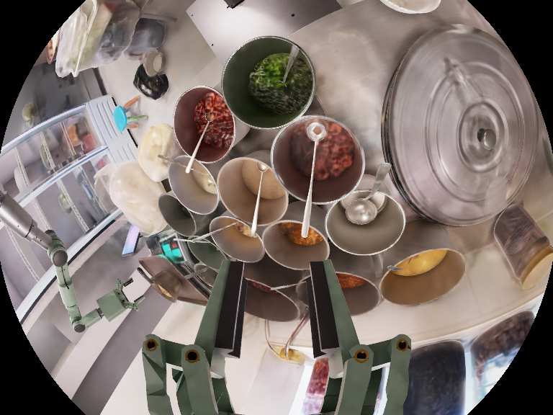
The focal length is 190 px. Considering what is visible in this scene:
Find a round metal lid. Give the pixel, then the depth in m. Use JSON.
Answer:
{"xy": [448, 111], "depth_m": 0.189}

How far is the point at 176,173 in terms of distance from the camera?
388 mm

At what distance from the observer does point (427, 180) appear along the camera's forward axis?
0.269 metres

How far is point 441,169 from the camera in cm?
24.5

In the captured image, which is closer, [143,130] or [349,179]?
[349,179]

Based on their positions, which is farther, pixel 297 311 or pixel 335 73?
pixel 297 311

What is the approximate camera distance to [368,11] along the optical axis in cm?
17.0

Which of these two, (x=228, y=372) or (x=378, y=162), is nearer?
(x=378, y=162)

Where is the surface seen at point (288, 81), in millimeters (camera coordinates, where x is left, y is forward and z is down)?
(-19, 266, -202)

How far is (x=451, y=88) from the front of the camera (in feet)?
0.549

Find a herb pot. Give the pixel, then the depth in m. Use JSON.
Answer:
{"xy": [237, 60], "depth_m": 0.219}

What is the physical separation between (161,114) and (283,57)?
1.519 m

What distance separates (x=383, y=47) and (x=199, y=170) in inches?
17.58

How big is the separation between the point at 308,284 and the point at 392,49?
1.154 ft

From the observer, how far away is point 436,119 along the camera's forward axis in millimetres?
208

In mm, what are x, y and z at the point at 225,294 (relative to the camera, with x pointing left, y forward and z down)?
(25, 85, 42)

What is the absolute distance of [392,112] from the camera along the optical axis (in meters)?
0.236

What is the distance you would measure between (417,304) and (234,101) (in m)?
0.554

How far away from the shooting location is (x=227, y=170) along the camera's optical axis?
34.1 centimetres
